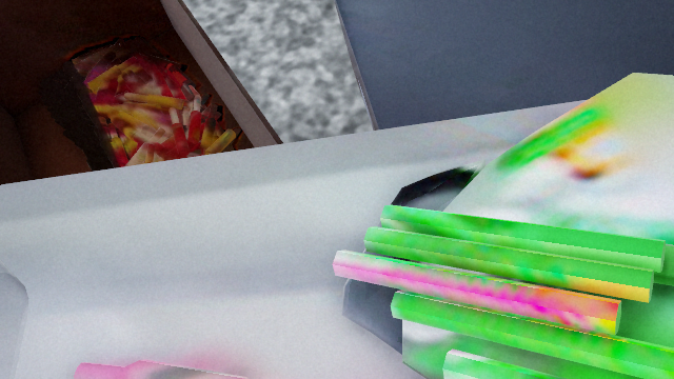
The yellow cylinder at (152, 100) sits 77 cm from the camera.
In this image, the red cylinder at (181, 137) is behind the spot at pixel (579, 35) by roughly 20 cm.
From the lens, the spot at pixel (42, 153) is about 79 cm away.
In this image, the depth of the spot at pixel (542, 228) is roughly 20 cm.
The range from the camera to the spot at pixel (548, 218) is 24 cm.
